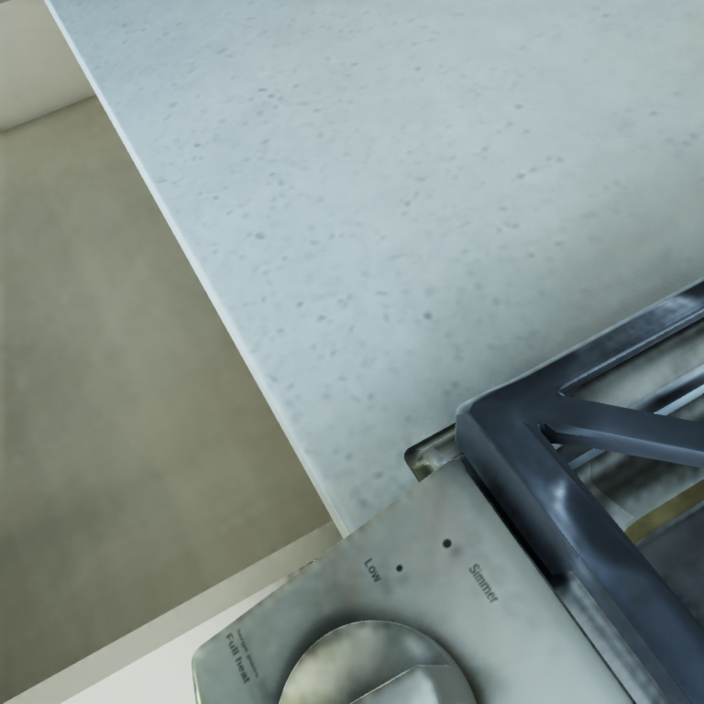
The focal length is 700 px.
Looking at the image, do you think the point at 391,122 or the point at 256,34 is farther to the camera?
the point at 256,34

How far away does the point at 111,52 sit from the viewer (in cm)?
41.9

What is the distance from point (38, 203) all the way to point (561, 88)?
1.598 feet

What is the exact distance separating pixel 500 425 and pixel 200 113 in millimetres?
261

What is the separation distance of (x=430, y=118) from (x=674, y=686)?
0.894 feet

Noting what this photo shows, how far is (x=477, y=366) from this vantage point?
0.857 feet

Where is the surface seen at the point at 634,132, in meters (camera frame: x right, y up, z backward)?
(0.132, 0.102, -0.326)

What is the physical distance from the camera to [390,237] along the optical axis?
305mm

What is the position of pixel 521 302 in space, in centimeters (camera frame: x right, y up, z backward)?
(6.7, 1.9, -27.6)

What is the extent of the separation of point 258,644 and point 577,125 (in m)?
0.269

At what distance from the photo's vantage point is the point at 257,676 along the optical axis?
20.0cm

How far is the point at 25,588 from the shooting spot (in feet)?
1.406

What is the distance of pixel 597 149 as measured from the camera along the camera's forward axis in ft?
1.057

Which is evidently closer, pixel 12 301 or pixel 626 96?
pixel 626 96

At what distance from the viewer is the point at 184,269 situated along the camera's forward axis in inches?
22.44

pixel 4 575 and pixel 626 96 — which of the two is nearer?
pixel 626 96

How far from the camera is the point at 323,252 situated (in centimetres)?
30.4
